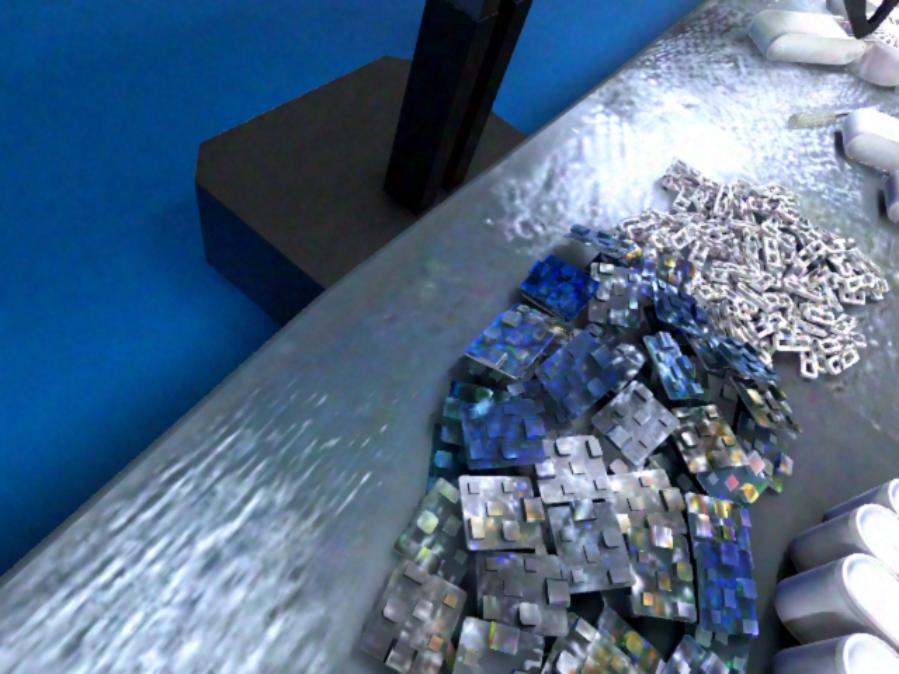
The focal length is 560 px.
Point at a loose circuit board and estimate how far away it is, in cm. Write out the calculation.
Position in the image: (517, 517)
Endpoints: (501, 476), (501, 549)
Size in the image = 549 - 476 = 73 px
True size ≈ 2.6 cm
Distance from the camera = focal length · true size / size in the image = 560 · 2.6 / 73 = 19.9 cm
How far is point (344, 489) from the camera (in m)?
0.203
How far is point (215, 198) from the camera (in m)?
0.888
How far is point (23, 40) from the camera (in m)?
1.282
